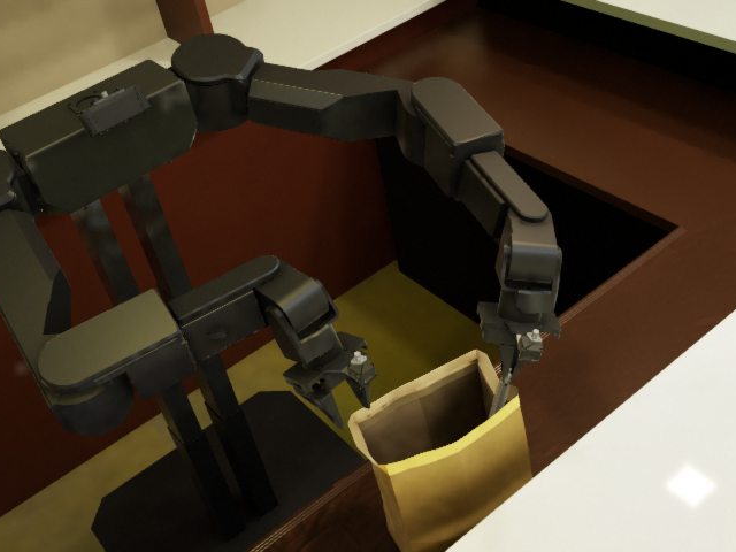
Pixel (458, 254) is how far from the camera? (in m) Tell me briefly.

Looks like 2.72 meters.

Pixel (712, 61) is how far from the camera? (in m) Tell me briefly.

Looks like 2.20 meters.

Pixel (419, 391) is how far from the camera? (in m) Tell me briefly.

Looks like 1.31 meters.

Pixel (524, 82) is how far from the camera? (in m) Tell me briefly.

Looks like 2.39 meters.

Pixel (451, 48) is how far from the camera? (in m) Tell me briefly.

Looks like 2.60 meters.

